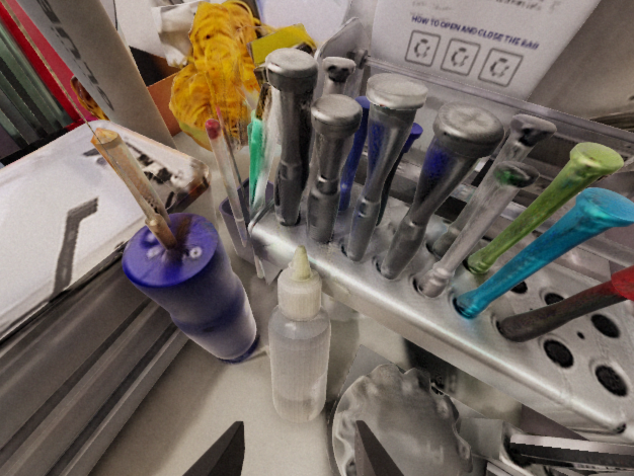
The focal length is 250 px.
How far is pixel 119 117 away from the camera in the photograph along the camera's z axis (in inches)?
6.71

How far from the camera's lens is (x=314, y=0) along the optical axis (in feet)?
0.613

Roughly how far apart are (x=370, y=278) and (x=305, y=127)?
7.9 cm

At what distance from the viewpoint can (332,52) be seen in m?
0.142

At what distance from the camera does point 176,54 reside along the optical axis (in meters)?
0.244

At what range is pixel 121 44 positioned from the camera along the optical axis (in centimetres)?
14.8

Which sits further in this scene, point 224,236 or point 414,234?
point 224,236

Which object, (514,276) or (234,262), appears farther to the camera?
(234,262)

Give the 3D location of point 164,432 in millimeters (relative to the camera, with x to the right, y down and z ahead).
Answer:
(-97, 124, 161)

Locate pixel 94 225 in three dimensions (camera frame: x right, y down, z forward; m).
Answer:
(-0.098, -0.006, 0.111)

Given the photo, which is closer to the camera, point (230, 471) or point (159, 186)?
point (230, 471)

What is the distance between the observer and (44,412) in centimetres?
10.7

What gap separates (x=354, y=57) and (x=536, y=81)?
10.0cm

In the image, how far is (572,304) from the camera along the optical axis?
9.2cm

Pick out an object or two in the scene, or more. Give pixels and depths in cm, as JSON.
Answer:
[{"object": "green screwdriver", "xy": [603, 157], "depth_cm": 8.2}, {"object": "blue tool holder", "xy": [210, 300], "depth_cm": 11.3}, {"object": "red-capped screwdriver", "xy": [596, 300], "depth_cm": 8.5}, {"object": "white dropper bottle", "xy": [309, 335], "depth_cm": 13.1}, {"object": "blue screwdriver", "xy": [601, 208], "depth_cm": 6.7}]

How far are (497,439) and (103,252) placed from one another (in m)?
0.209

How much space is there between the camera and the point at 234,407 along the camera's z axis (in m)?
0.170

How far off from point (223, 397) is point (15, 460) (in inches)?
3.70
